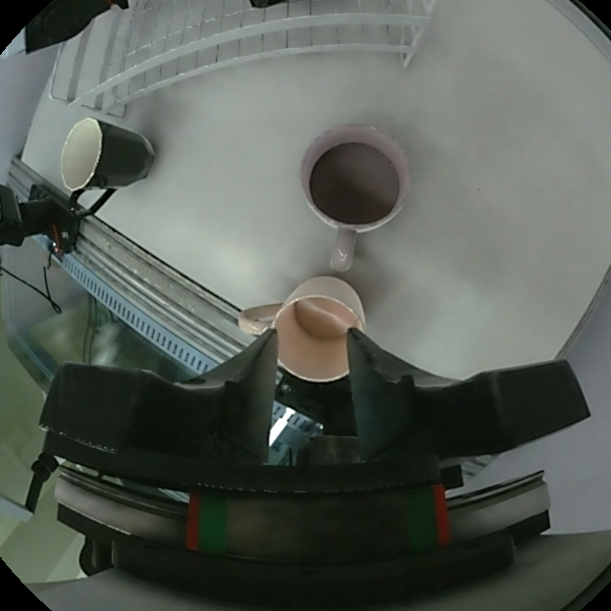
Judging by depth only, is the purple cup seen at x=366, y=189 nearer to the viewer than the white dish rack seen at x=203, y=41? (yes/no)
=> No.
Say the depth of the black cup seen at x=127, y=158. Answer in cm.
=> Depth: 24.0cm.
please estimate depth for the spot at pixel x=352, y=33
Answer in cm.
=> The spot at pixel x=352, y=33 sits about 21.8cm away.
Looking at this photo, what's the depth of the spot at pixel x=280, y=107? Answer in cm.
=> The camera is 26.5cm from the spot at pixel x=280, y=107.
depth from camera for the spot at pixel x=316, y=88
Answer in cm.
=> Roughly 25.1cm.
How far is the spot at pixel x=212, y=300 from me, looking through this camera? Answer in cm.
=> Roughly 35.1cm.
